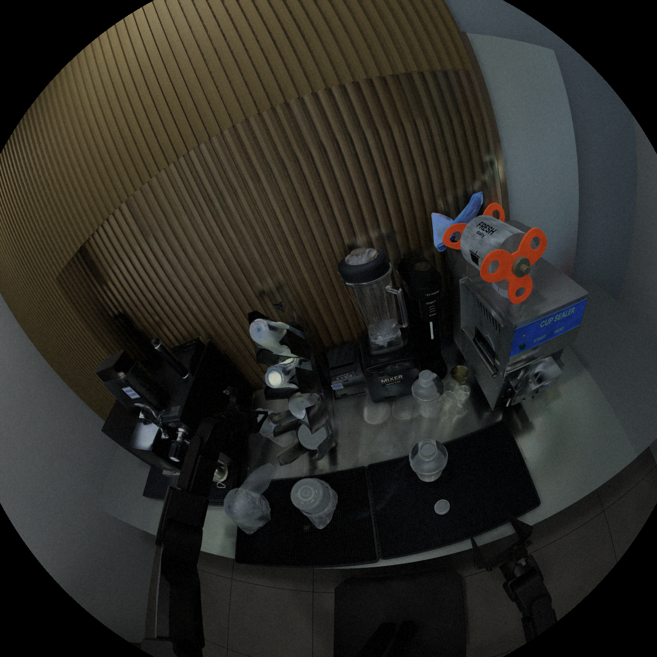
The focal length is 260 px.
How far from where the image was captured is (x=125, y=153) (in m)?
0.495

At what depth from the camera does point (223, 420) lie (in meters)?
0.626

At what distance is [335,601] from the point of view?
726 millimetres

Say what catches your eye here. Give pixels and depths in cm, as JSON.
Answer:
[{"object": "black rubber bar mat", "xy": [476, 472], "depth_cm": 55.3}, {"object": "dispenser rack", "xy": [312, 416], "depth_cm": 66.4}, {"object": "grey sealing machine", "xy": [494, 306], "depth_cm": 45.3}, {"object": "clear shaker", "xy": [433, 463], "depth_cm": 48.9}]

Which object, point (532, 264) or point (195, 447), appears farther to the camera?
point (195, 447)

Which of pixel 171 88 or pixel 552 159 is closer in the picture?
pixel 171 88

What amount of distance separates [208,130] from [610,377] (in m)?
1.545

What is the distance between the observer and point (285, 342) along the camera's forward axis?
679mm

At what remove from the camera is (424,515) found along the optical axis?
1.723 ft

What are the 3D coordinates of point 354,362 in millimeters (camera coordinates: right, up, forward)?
(92, -119, 886)

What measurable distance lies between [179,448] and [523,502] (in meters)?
0.968

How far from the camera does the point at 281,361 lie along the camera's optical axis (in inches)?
32.96

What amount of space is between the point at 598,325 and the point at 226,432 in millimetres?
1459

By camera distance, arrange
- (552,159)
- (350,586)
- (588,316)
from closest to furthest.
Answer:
(552,159) → (588,316) → (350,586)

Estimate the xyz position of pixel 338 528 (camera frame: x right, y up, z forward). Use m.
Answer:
(0.028, -0.566, 0.570)

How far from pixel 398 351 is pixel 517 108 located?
3.164ft

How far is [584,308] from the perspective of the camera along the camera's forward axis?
0.412 metres

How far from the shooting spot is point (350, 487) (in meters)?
0.663
